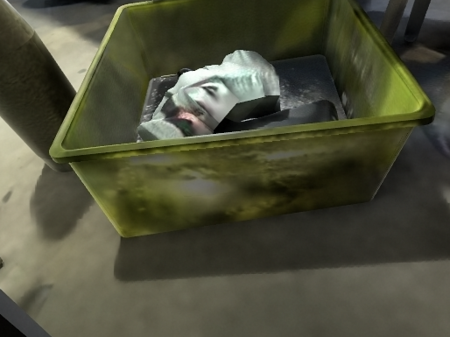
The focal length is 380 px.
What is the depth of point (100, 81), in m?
0.495
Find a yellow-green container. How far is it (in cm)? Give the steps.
Location: (261, 179)
Opposite edges: (58, 131), (414, 78)
Size in pixels = sqrt((414 - 58)^2 + (131 - 78)^2) = 360 px
Real size ≈ 36.8 cm
Distance = focal length * real size / size in pixels = 380 * 36.8 / 360 = 38.8 cm
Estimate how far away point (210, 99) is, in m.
0.454
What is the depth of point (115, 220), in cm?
44.4
